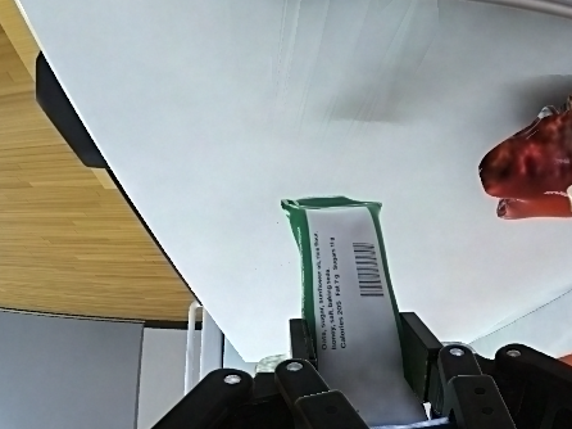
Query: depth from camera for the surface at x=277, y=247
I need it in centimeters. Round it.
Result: 39cm
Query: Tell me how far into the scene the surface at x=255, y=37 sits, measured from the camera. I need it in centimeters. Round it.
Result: 18cm
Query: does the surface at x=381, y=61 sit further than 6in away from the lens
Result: Yep
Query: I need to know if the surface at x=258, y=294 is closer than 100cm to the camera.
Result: Yep
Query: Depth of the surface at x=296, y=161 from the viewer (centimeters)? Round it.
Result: 27cm
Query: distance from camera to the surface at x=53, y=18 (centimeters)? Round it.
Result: 16cm
